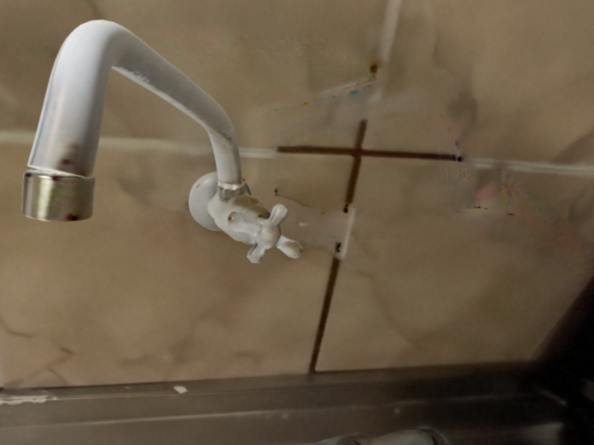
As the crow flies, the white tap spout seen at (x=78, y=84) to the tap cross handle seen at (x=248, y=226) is 21.4 cm.
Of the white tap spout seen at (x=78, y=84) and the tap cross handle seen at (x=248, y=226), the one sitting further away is the tap cross handle.
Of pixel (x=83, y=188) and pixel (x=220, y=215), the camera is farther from pixel (x=220, y=215).
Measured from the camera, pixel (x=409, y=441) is 60.1 cm away.
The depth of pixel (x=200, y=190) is 46.3 cm.
